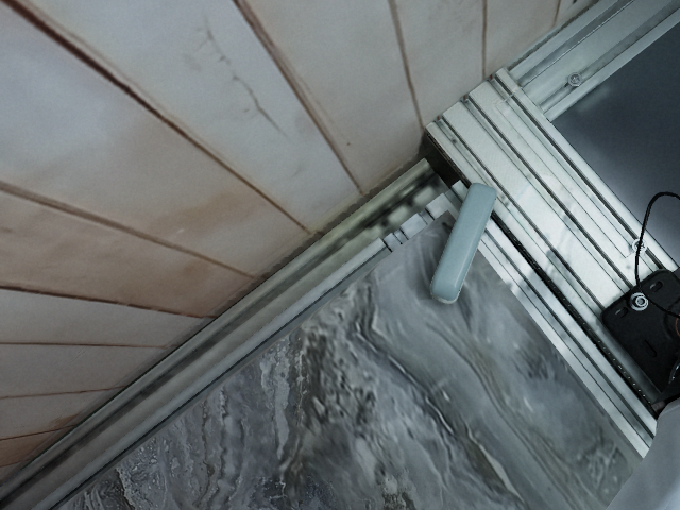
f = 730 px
Input: Which is the more distant of the spot at pixel (198,64) and the pale blue stapler near (466,242)?
Output: pale blue stapler near (466,242)
Input: Which is the more distant of the spot at pixel (437,63) and the spot at pixel (260,251)?
Output: spot at pixel (260,251)
Input: Which is the more distant of the spot at pixel (589,391) and the spot at pixel (122,394)?
Output: spot at pixel (122,394)
Input: In this photo, does the spot at pixel (556,179) lie less than 40 in from the point the shot was taken from? Answer yes or no.
Output: Yes
Input: How far is the spot at pixel (491,275) from where the picture was taken? Give it in inches. Number only.
Output: 25.0
Input: How far is the spot at pixel (198,64) located from the pale blue stapler near (466,242)? Give it in inches. Number only.
Output: 12.3
